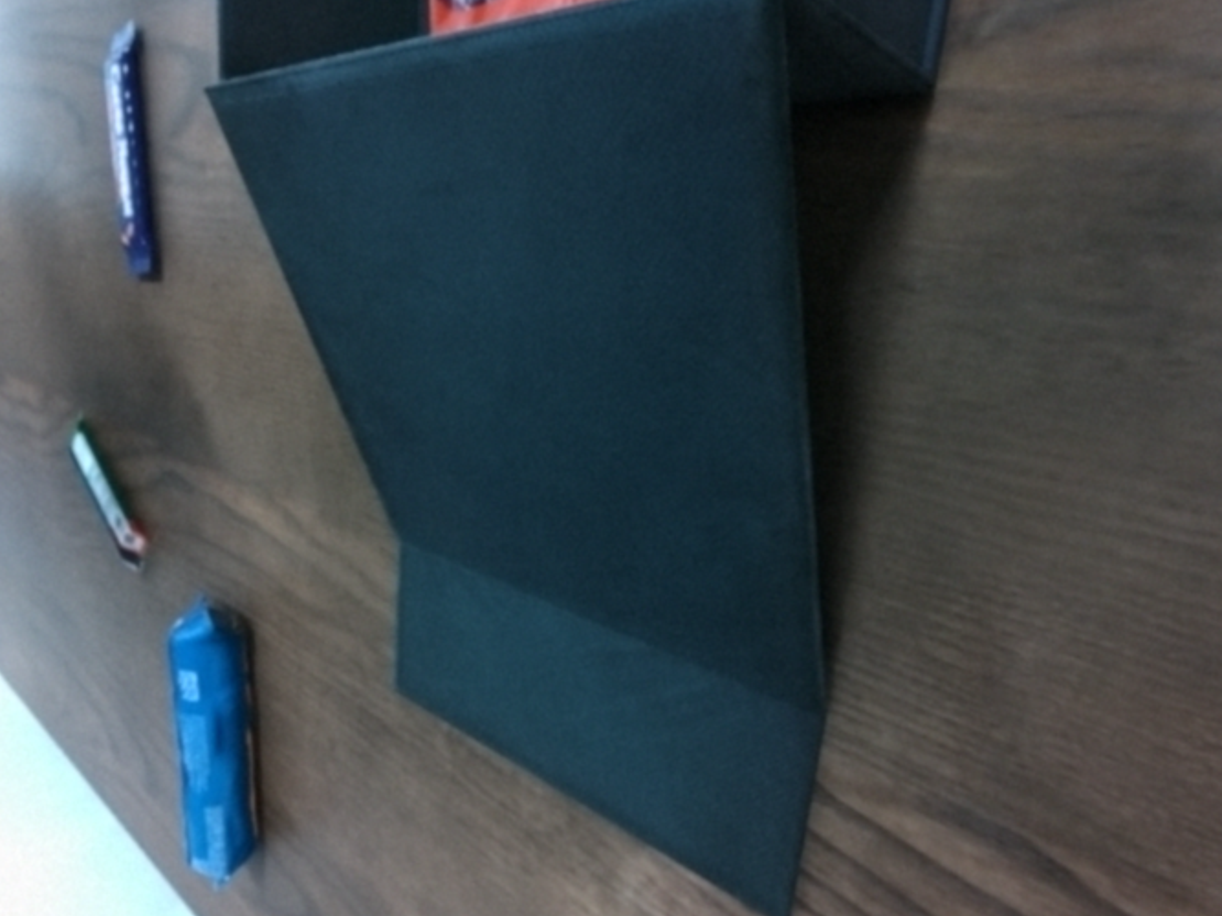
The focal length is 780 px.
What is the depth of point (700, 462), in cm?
19.9
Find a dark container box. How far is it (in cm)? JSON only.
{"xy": [490, 358], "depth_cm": 23.1}
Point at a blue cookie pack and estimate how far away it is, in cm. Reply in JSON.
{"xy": [217, 796], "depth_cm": 45.1}
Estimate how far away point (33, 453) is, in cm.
68.1
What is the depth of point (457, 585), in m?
0.324
